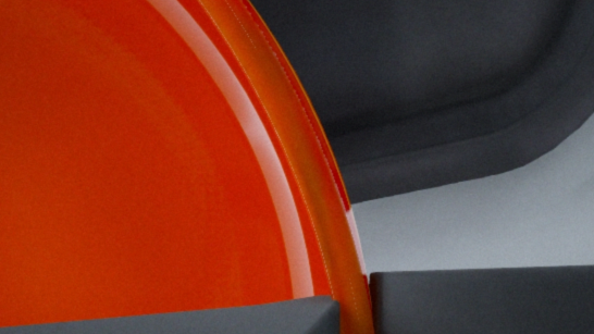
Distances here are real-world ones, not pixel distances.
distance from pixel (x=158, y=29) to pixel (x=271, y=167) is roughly three centimetres
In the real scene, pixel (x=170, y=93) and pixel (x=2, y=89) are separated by four centimetres, point to point.
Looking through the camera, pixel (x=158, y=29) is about twelve centimetres away.
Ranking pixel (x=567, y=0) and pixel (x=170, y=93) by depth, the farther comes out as pixel (x=567, y=0).
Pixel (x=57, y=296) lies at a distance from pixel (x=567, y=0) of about fourteen centimetres.
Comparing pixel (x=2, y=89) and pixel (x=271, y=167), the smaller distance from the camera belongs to pixel (x=271, y=167).
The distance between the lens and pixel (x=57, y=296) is fifteen centimetres.
